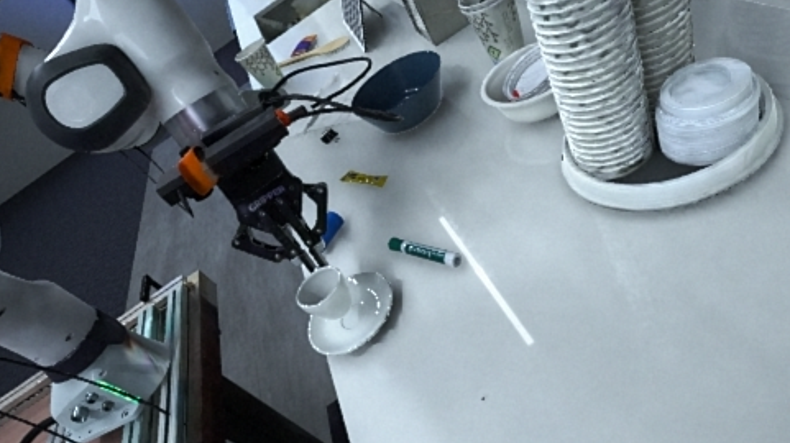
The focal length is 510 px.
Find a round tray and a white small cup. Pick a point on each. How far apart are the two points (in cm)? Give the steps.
Round tray: at (677, 186), depth ≈ 50.9 cm
White small cup: at (329, 301), depth ≈ 56.0 cm
Offset in the image plane ≈ 37.7 cm
Depth offset = 56.0 − 50.9 = 5.1 cm
Distance = √(offset in the image plane² + depth offset²) = √(37.7² + 5.1²) = 38.0 cm
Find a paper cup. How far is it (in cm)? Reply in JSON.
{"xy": [491, 23], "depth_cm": 80.2}
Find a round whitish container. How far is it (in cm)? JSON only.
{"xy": [708, 104], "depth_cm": 48.7}
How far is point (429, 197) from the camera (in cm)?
73.8
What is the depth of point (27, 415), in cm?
109.2
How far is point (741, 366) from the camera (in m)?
0.404
